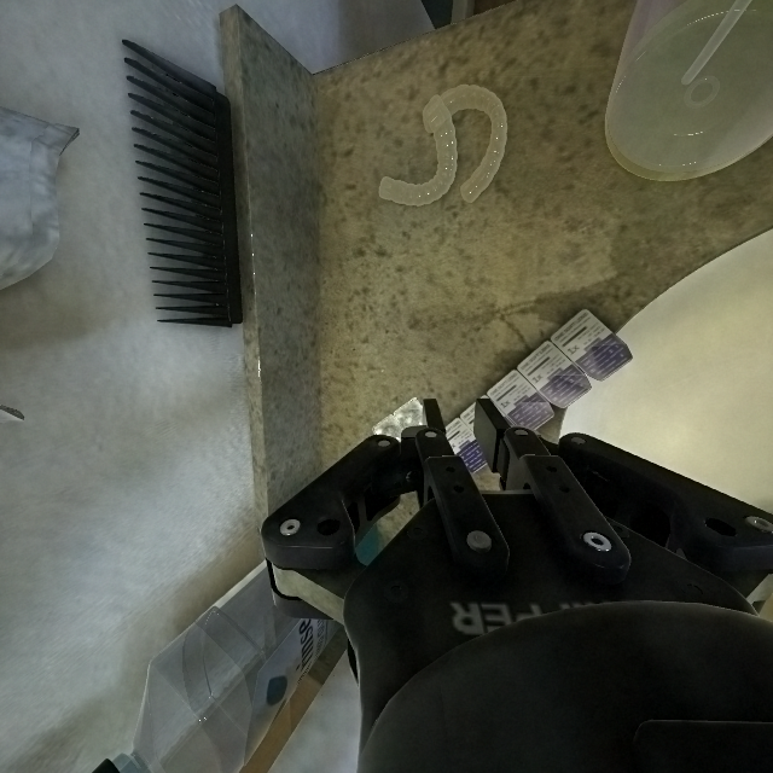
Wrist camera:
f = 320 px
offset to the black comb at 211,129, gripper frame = 0.154 metres left, 0.160 metres up, 0.096 metres forward
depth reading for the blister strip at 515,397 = 0.239 metres
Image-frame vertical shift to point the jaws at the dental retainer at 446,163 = up
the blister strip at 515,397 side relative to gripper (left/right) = right
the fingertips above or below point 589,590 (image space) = above
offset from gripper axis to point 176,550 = 0.200 metres left, 0.130 metres down
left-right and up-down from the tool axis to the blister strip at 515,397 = 0.058 metres right, 0.016 metres down
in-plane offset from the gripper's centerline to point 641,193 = 0.113 metres right, 0.116 metres up
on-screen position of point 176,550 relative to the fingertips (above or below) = below
